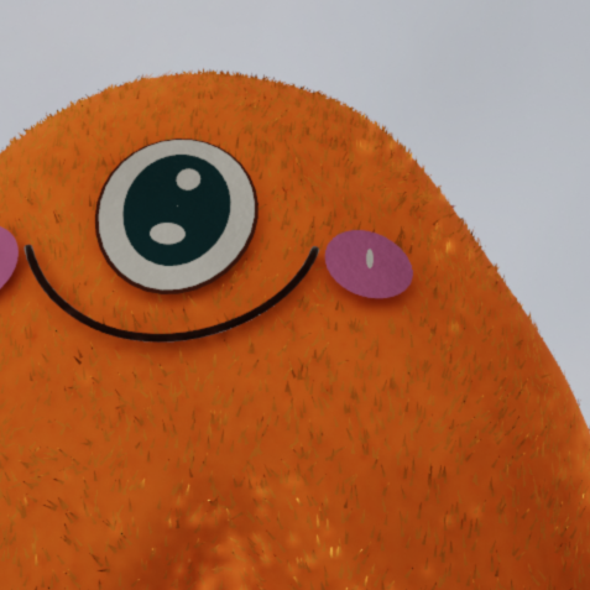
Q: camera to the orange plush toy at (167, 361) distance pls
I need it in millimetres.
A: 92 mm
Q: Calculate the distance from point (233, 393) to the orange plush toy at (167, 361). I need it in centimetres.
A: 0.7 cm
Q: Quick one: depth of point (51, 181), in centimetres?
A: 10.5 cm
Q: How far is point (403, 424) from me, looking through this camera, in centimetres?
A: 9.1 cm
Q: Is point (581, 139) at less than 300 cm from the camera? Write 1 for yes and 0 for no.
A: 1
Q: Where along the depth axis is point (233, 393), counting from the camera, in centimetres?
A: 9.0 cm
